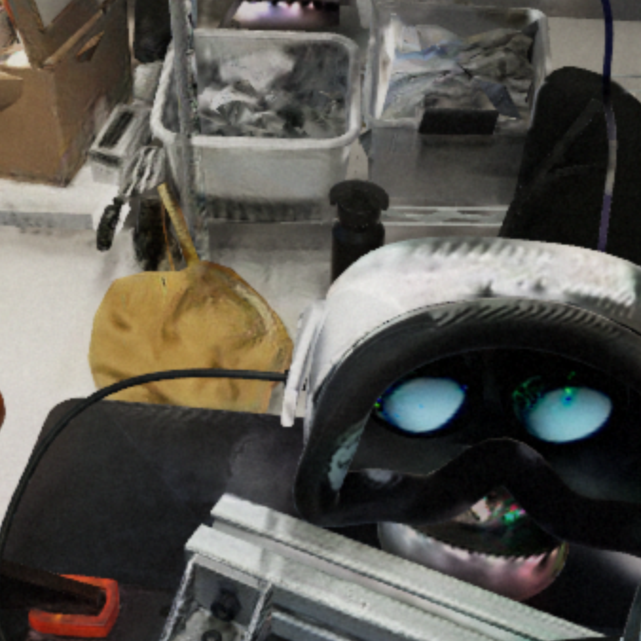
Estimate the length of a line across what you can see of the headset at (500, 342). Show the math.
Real size ≈ 12.0 cm
Opposite edges: (484, 496), (512, 239)
Size in the image = √((512 − 484)² + (496 − 239)²) = 259 px
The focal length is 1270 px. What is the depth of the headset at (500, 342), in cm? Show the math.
Distance from the camera = focal length × real size ÷ size in the image = 1270 × 12.0 ÷ 259 = 58.8 cm
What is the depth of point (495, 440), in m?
0.581
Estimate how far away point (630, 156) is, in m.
1.718
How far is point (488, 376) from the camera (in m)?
0.593
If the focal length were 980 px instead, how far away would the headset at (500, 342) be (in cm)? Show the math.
Distance from the camera = focal length × real size ÷ size in the image = 980 × 12.0 ÷ 259 = 45.4 cm
